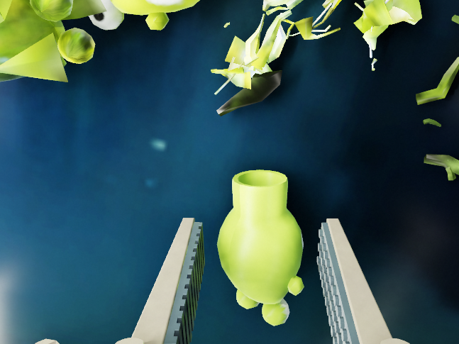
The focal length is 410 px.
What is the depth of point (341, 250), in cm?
13.4
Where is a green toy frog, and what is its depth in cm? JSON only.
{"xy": [272, 235], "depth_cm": 14.3}
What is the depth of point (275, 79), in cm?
14.0
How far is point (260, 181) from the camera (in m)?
0.160
